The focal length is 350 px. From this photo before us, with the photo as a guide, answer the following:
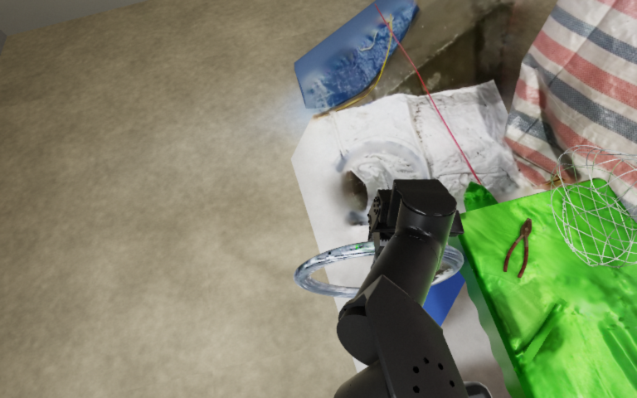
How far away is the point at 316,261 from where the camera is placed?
83.4 centimetres

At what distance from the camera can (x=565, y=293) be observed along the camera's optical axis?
95.1cm

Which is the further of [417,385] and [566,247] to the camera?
[566,247]

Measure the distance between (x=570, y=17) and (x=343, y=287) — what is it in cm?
124.6

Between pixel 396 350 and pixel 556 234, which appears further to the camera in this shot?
pixel 556 234

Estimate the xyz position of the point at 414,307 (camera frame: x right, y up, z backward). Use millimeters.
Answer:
(89, -101, -326)

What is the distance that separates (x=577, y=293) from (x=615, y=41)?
865 millimetres

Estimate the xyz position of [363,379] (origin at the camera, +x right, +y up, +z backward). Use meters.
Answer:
(0.041, -0.162, -0.313)

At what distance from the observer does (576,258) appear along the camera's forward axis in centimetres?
98.9

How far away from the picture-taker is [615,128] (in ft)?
4.240

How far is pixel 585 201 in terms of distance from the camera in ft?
3.483

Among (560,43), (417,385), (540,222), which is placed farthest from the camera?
(560,43)

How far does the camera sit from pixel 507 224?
105.9 centimetres

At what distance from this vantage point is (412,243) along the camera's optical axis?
17.79 inches

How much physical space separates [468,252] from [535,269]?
18.1cm

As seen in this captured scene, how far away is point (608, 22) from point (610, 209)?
0.639m

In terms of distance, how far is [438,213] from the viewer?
1.511 feet
